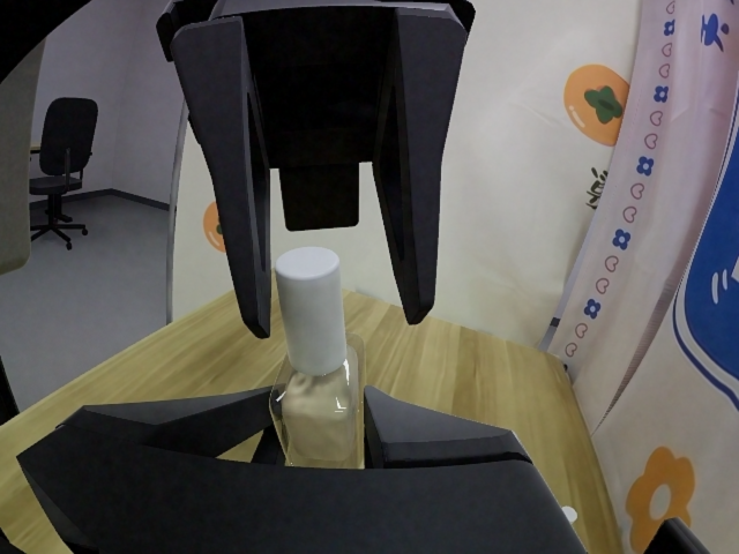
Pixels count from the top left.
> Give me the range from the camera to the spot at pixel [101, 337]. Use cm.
approx. 139.1 centimeters
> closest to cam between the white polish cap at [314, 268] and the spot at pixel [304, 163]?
the white polish cap at [314, 268]
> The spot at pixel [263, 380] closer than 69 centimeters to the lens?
yes
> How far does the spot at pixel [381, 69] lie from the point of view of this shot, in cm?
approx. 10.2 centimeters
